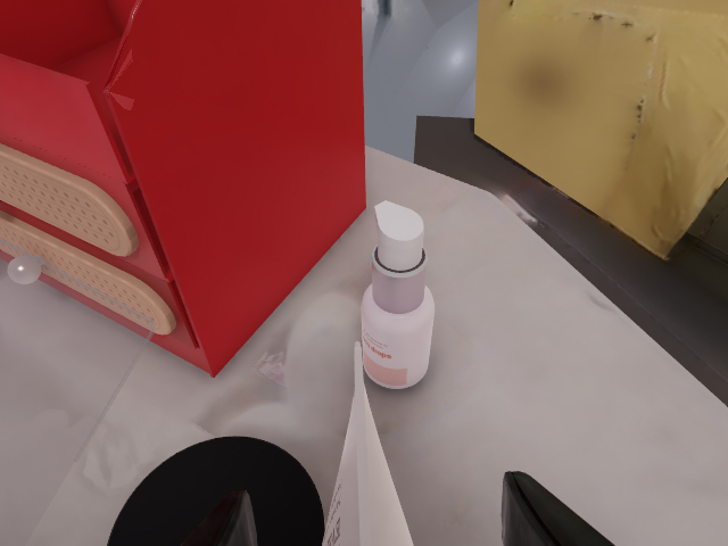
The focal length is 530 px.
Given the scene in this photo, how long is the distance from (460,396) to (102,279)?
199 mm

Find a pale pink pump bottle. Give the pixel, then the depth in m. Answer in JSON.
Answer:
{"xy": [385, 312], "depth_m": 0.253}

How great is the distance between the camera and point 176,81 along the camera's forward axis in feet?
0.664

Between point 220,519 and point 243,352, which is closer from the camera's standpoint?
point 220,519

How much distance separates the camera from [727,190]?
512 millimetres

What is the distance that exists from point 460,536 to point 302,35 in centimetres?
24.9

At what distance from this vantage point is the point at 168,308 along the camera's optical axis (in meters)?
0.262

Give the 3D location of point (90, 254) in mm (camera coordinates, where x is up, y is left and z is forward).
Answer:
(10, 141, 271)

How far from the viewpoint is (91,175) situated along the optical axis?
0.213 metres

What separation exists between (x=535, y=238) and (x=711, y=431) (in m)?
0.160

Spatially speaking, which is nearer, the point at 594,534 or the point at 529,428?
the point at 594,534

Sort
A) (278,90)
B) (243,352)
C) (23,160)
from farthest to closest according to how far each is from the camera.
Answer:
(243,352) > (278,90) > (23,160)

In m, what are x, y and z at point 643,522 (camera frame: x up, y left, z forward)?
(-0.115, -0.128, 0.242)

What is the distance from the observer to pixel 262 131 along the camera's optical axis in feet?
0.849

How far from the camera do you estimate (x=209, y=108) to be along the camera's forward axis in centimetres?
22.3

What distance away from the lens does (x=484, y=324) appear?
1.060 feet

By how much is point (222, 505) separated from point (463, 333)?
247 millimetres

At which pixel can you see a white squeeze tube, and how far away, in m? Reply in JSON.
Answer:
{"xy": [382, 516], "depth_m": 0.101}

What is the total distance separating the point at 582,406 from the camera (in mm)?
283
